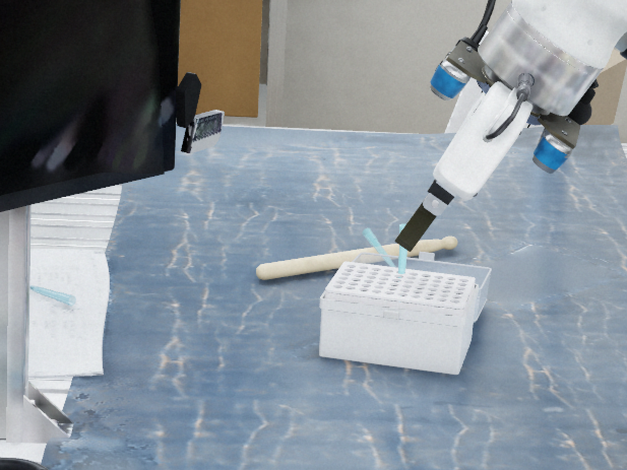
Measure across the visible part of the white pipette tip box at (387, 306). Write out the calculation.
Actual span ≈ 13.6 cm
Opposite edges: (320, 297), (477, 318)
Span in pixels = √((477 - 320)² + (318 - 297)²) = 158 px
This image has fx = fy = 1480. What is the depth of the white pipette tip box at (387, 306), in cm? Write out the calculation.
Depth = focal length × actual span / span in pixels = 1480 × 13.6 / 158 = 127.4 cm
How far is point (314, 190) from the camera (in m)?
1.650
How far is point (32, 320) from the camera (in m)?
1.220
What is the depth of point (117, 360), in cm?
115.7
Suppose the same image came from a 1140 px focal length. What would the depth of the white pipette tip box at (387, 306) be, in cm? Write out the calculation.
Depth = focal length × actual span / span in pixels = 1140 × 13.6 / 158 = 98.1 cm
